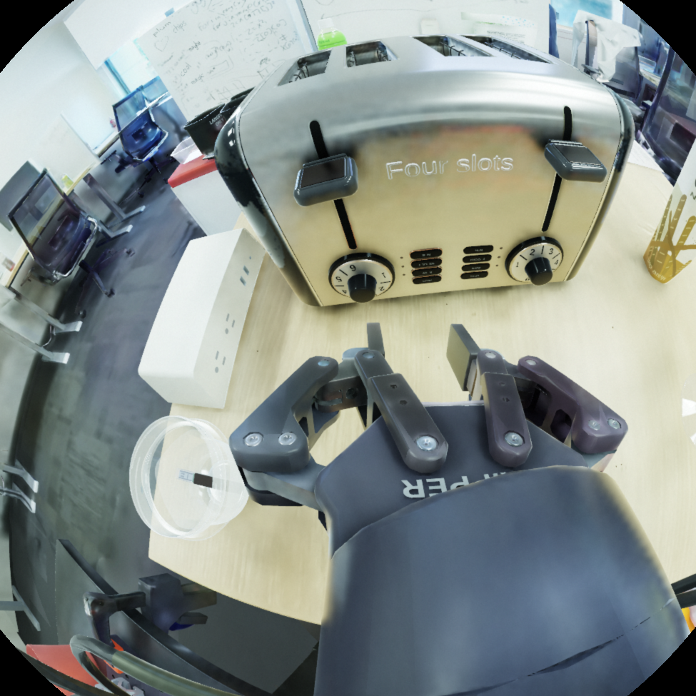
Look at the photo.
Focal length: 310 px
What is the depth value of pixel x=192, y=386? Roughly 23.5 cm from the viewpoint.
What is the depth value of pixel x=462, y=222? Roughly 18.0 cm from the viewpoint.
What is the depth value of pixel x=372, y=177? Roughly 15.4 cm from the viewpoint.
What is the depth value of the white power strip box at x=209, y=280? Roughly 26.5 cm from the viewpoint.
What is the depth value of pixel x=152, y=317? Roughly 149.3 cm from the viewpoint.
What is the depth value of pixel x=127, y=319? Roughly 156.4 cm from the viewpoint.
